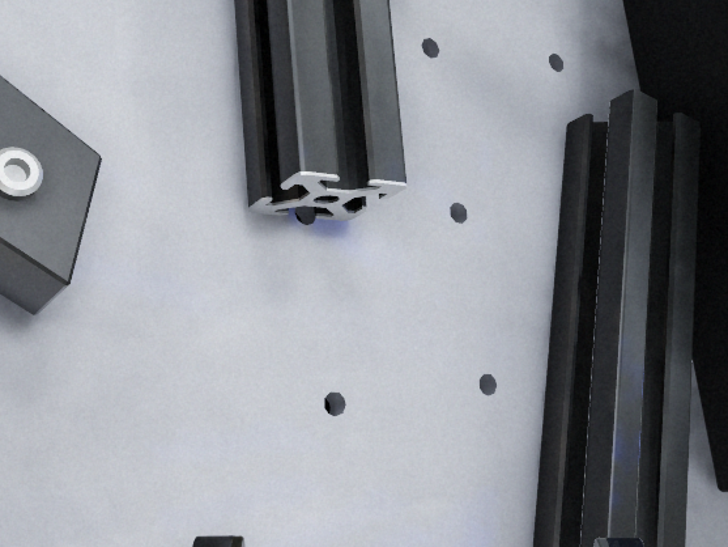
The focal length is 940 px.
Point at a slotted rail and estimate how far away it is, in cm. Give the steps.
Pixel: (335, 138)
Edge pixels: (240, 98), (397, 87)
Size in the image = √((397 - 240)² + (98 - 87)²) = 157 px
Physical size ≈ 3.3 cm
Depth = focal length · physical size / size in the image = 940 · 3.3 / 157 = 19.8 cm
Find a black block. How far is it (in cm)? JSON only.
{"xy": [22, 204], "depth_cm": 14.9}
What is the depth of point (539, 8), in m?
0.256
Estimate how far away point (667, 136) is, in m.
0.243
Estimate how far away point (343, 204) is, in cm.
20.1
